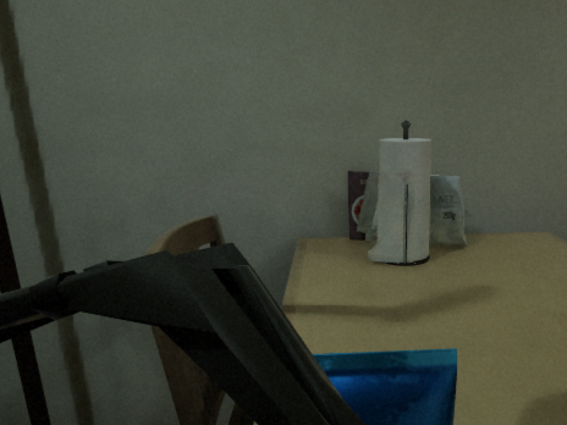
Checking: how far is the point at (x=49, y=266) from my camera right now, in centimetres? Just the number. 144.3
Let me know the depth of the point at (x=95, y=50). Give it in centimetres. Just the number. 131.4
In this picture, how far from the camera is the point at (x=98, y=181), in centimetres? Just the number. 138.1
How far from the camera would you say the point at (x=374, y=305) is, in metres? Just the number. 0.825
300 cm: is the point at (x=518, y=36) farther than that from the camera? no
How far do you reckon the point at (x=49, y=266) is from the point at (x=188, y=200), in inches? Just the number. 16.8
